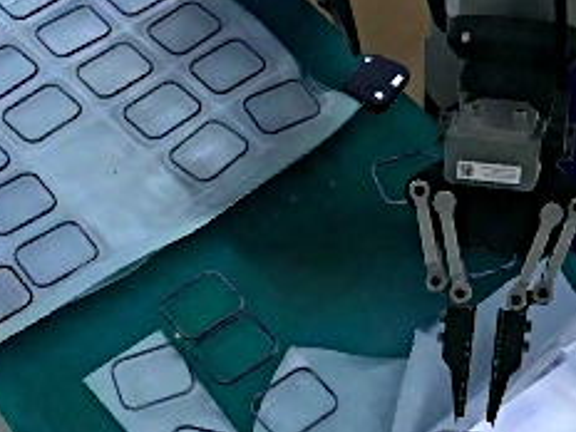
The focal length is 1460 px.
distance the white rectangular sheet at (98, 155) to the white paper strip at (197, 405):
18.8 cm
the white paper strip at (197, 405) z distance from camera:
82.5 cm
sensor-to-white rectangular sheet at (98, 155) distance:
92.6 cm
the spot at (500, 43) z-depth:
68.3 cm
the spot at (100, 261) ↔ the spot at (430, 386) distance:
21.1 cm
viewer distance to the spot at (165, 338):
85.4 cm
z offset the spot at (100, 261) from the spot at (470, 88):
16.9 cm
farthest of the spot at (430, 386) and the spot at (396, 43):
the spot at (396, 43)
